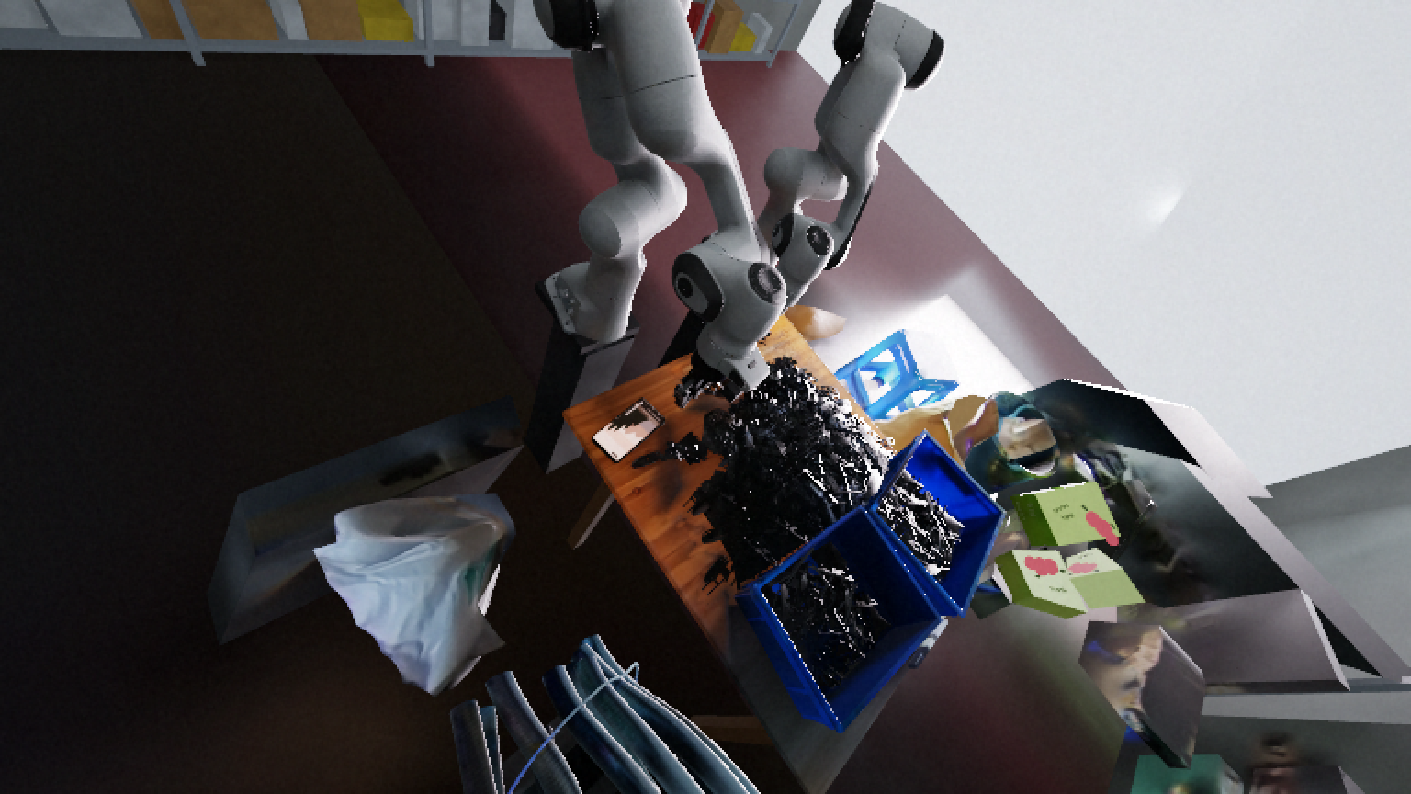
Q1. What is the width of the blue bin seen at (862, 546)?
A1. I'd say 0.344 meters.

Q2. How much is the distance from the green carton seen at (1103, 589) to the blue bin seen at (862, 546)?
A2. My estimate is 1.067 meters.

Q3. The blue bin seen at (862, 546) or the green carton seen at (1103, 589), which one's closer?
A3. The blue bin is closer to the camera.

